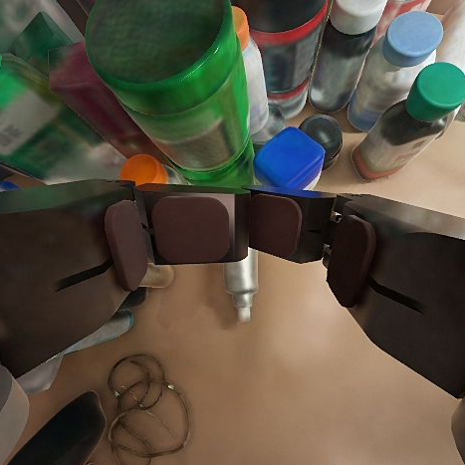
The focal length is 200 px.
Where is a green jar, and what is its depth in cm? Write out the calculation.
Pixel: (182, 28)
Edge pixels: (107, 86), (241, 53)
Size in pixels = √((241 - 107)² + (86 - 53)²) = 138 px
True size ≈ 8.6 cm
Distance = focal length × true size / size in pixels = 200 × 8.6 / 138 = 12.5 cm
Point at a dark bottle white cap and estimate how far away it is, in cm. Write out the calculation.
Pixel: (338, 54)
Edge pixels: (322, 34), (369, 50)
Size in pixels = √((369 - 322)² + (50 - 34)²) = 50 px
True size ≈ 5.5 cm
Distance = focal length × true size / size in pixels = 200 × 5.5 / 50 = 22.0 cm
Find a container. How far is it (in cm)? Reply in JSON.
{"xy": [287, 103], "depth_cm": 26.7}
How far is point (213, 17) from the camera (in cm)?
11.5
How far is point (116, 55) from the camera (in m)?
0.119
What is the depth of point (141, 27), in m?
0.119
